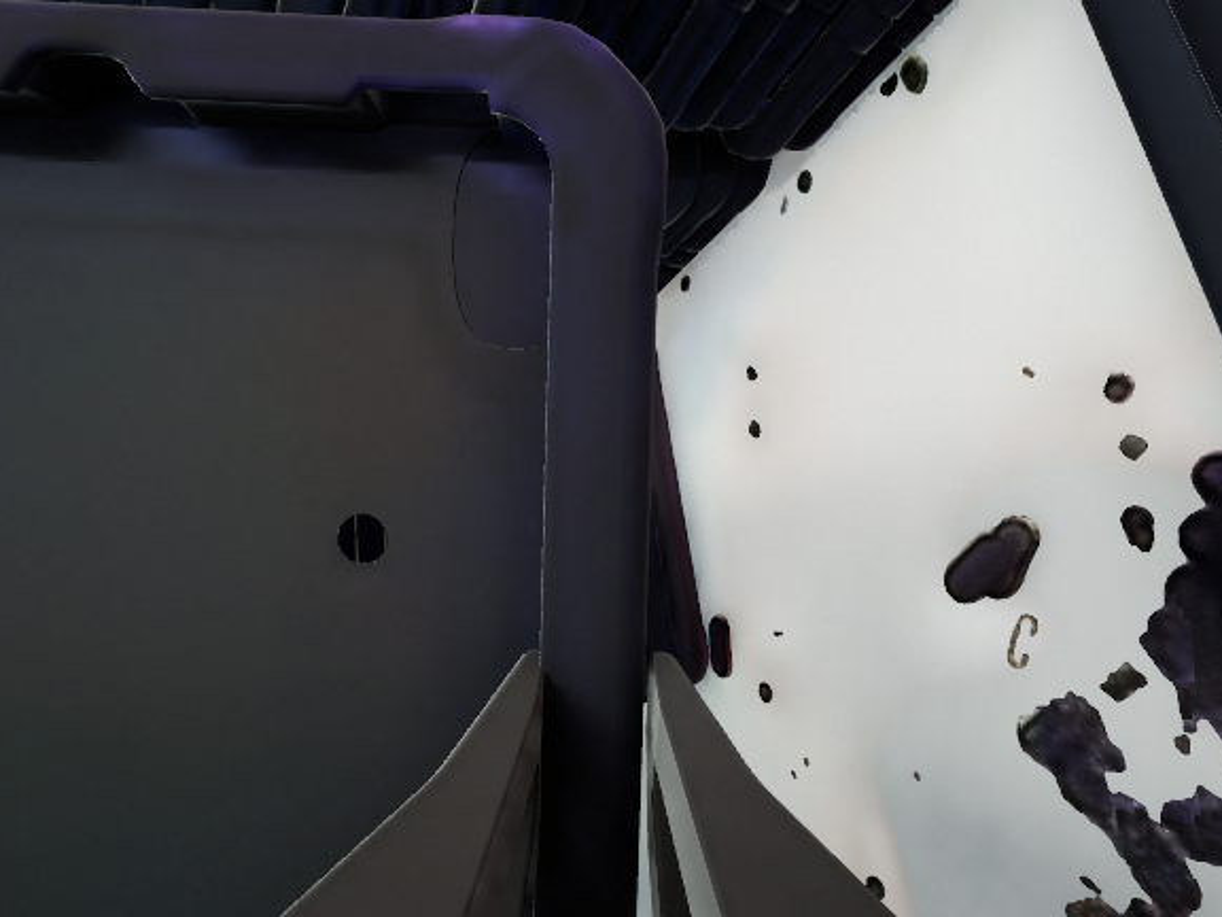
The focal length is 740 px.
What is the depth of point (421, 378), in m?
0.11
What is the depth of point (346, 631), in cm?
10.9
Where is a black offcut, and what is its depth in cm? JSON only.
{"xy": [979, 576], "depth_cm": 24.4}
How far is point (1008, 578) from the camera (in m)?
0.23
